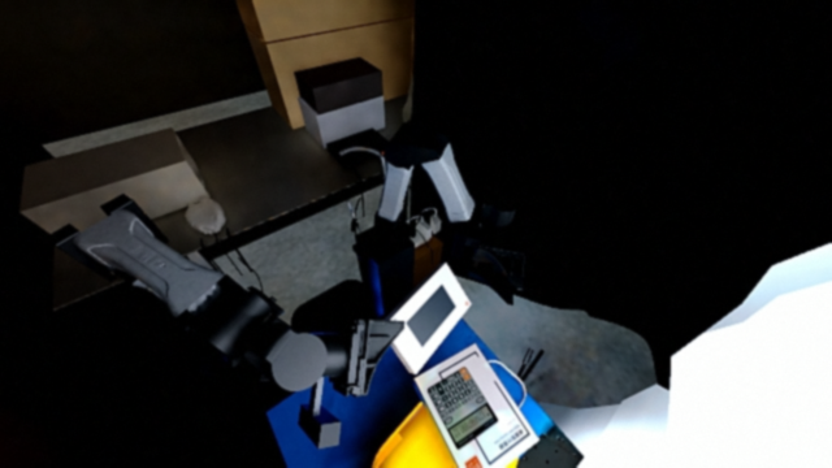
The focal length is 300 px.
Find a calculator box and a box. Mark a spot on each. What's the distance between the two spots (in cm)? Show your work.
Calculator box: pixel (473, 417), depth: about 48.8 cm
Box: pixel (429, 306), depth: about 52.3 cm
Offset in the image plane: about 18.9 cm
Depth offset = 52.3 - 48.8 = 3.5 cm
Distance = sqrt(offset in the image plane^2 + depth offset^2) = sqrt(18.9^2 + 3.5^2) = 19.2 cm
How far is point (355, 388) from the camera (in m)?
0.39
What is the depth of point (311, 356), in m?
0.32
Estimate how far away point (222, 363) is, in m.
0.74
